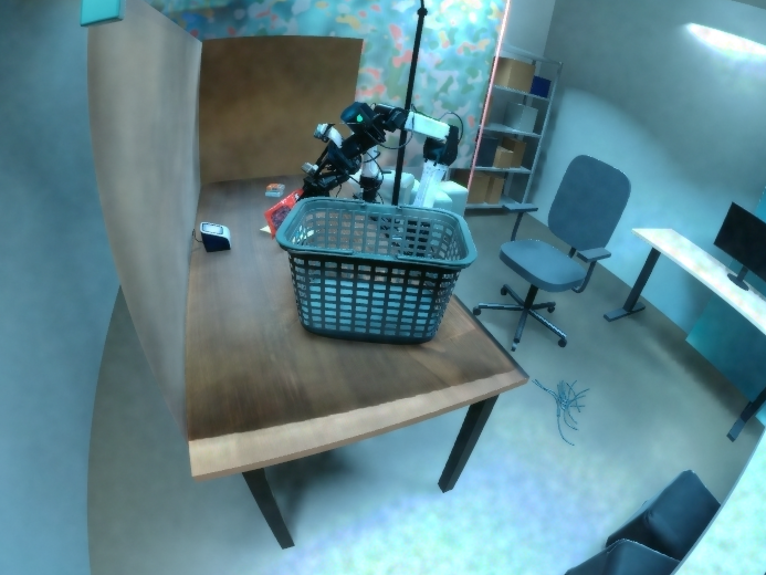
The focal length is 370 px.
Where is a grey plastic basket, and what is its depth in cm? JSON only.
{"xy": [354, 310], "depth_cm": 84.8}
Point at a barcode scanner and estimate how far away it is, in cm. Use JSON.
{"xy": [217, 234], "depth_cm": 112.0}
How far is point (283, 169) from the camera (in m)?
1.852
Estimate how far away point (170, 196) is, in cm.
77.6
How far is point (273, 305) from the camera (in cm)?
99.2
